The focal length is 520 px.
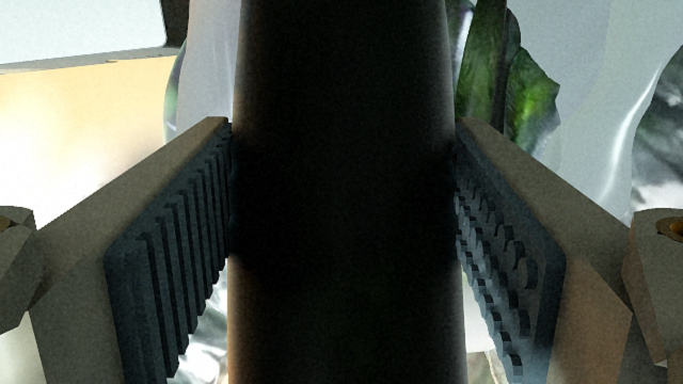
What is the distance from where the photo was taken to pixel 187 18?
2.265 feet

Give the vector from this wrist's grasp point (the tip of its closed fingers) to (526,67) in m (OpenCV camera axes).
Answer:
(0.165, -0.106, 0.363)

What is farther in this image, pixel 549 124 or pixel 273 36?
pixel 549 124

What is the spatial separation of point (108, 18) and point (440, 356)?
63.9cm

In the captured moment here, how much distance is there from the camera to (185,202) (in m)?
0.07

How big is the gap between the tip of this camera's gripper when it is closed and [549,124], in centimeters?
39.8

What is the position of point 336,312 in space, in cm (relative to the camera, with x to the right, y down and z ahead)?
(-0.1, 1.7, 7.5)

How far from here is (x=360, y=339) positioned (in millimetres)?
74

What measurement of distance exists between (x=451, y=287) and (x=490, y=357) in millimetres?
479

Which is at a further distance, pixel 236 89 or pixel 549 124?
pixel 549 124

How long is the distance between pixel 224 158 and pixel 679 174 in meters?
0.41

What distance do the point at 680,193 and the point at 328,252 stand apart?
16.08 inches

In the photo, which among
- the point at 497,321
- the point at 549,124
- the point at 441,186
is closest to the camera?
the point at 497,321

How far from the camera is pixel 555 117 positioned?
446mm

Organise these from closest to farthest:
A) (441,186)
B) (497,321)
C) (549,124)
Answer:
(497,321)
(441,186)
(549,124)

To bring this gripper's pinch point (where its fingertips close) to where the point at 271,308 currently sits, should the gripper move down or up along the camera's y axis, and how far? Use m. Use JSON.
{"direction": "down", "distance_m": 0.022}

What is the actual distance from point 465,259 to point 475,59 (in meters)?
0.41

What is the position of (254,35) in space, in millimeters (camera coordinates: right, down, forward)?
(-15, -27, 90)

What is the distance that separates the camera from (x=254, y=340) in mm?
80

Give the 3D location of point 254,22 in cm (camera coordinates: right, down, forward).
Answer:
(-1.5, -2.9, 9.0)

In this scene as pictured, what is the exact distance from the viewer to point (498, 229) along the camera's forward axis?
62 mm

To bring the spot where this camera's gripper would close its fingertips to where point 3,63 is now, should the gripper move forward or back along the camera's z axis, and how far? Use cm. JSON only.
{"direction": "forward", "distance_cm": 51.7}

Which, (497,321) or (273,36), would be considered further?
(273,36)

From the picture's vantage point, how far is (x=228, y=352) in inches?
3.43

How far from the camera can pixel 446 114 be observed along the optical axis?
0.09m

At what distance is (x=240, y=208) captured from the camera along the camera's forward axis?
85 mm
